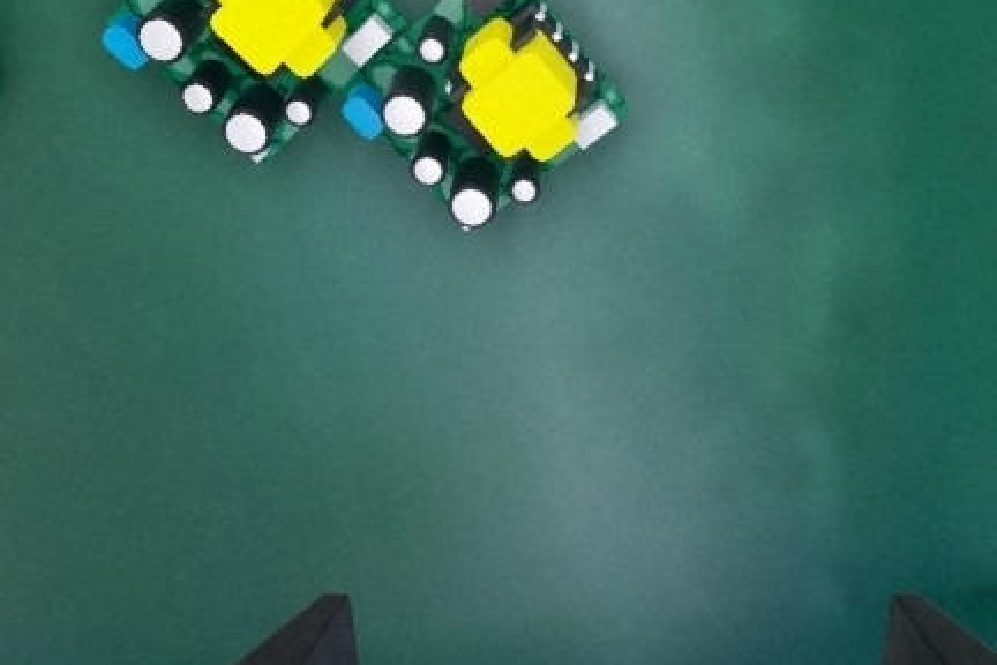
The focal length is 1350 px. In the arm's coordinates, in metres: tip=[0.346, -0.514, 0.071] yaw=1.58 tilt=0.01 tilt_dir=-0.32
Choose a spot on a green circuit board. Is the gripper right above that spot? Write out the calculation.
Green circuit board: pixel (492, 58)
Where the gripper would land: (617, 220)
Offset right in the image ≈ -0.019 m
Offset up in the image ≈ 0.034 m
Image right, in the arm's axes = (cos(yaw), sin(yaw)) = (cos(1.58), sin(1.58)) = (-0.009, 1.000)
Image up, in the arm's axes = (-sin(yaw), cos(yaw)) = (-1.000, -0.009)
Move = offset right × image right + offset up × image up = -0.019 × (-0.009, 1.000) + 0.034 × (-1.000, -0.009) = (-0.034, -0.019) m
Target = tip + move = (0.346, -0.514) + (-0.034, -0.019) = (0.312, -0.533) m
Length of the move = √((-0.034)² + (-0.019)²) = 0.039 m
Lined up (within 0.02 m)? 0.039 ≥ 0.02, so no
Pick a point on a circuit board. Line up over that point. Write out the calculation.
Circuit board: pixel (291, 19)
Where the gripper would land: (617, 220)
Offset right in the image ≈ -0.048 m
Offset up in the image ≈ 0.040 m
Image right, in the arm's axes = (cos(yaw), sin(yaw)) = (cos(1.58), sin(1.58)) = (-0.009, 1.000)
Image up, in the arm's axes = (-sin(yaw), cos(yaw)) = (-1.000, -0.009)
Move = offset right × image right + offset up × image up = -0.048 × (-0.009, 1.000) + 0.040 × (-1.000, -0.009) = (-0.040, -0.048) m
Target = tip + move = (0.346, -0.514) + (-0.040, -0.048) = (0.306, -0.562) m
Length of the move = √((-0.040)² + (-0.048)²) = 0.062 m
Already lined up (within 0.02 m)? 0.062 ≥ 0.02, so no
